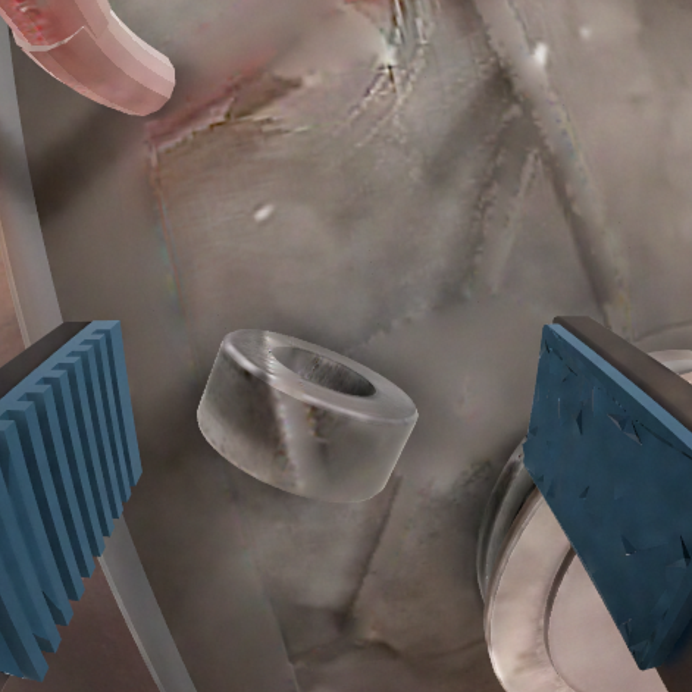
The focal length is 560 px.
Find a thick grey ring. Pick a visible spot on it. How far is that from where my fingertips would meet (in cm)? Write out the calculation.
Where the fingertips would meet: pixel (329, 401), depth ≈ 7.6 cm
Thick grey ring: pixel (275, 419), depth ≈ 9.4 cm
Ahead = object depth − fingertip depth = 9.4 − 7.6 = 1.8 cm
Right of the fingertips ≈ -0.8 cm
Down from the fingertips ≈ 0.5 cm
Straight-line distance = √(ahead² + right² + down²) = √(1.8² + (-0.8)² + 0.5²) = 2.0 cm
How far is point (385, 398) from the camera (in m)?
0.109
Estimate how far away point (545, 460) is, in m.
0.068
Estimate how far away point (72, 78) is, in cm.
8.8
